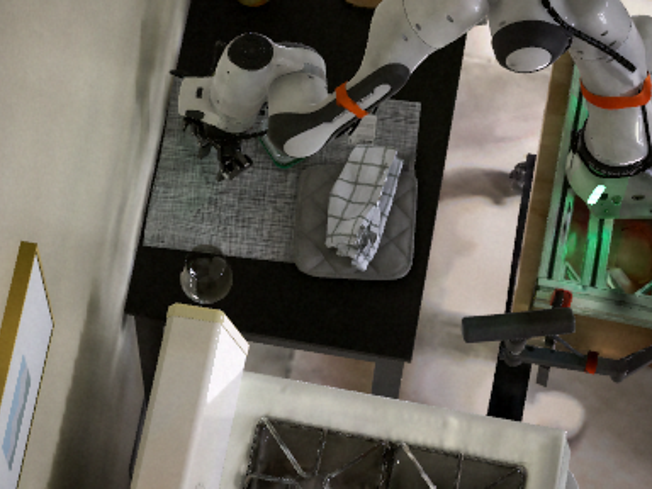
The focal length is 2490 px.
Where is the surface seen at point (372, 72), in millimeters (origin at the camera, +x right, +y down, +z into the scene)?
(72, -264, 3819)

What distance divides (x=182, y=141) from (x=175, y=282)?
10.46 inches

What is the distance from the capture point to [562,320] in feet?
12.150

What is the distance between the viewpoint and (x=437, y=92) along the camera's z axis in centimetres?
445.4

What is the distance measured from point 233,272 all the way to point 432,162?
407 mm

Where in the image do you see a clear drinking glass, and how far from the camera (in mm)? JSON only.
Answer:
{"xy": [209, 277], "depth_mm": 4308}

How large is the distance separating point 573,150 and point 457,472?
2.096 feet

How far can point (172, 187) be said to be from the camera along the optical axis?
4373 millimetres

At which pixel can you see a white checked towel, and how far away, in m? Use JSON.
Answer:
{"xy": [370, 209], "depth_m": 4.296}

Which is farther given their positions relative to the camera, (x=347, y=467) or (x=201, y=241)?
(x=201, y=241)

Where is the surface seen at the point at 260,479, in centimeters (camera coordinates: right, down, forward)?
(-10.6, 38.1, 404.0)

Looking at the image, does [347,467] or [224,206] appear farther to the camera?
[224,206]

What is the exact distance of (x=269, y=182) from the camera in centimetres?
438.1

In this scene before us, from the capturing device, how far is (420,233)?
14.286ft

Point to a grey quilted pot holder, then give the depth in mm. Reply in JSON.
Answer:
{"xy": [399, 257], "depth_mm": 4318}

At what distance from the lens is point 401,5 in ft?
12.444

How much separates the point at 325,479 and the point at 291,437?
0.118 meters

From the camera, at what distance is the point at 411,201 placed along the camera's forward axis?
14.318 ft

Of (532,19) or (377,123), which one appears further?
(377,123)

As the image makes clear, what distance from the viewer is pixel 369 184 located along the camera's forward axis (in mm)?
4335
